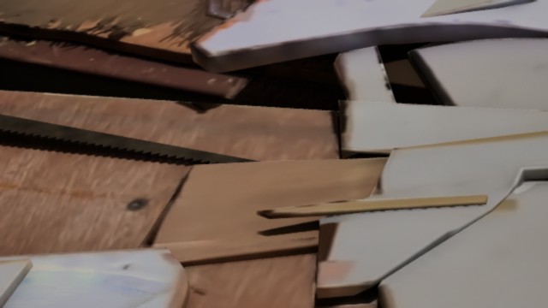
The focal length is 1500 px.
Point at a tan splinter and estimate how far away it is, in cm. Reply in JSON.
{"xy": [324, 210], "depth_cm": 55.5}
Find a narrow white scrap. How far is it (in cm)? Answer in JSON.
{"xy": [354, 79], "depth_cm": 64.2}
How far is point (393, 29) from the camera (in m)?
0.661
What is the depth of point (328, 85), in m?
0.699
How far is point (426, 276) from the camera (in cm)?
51.9
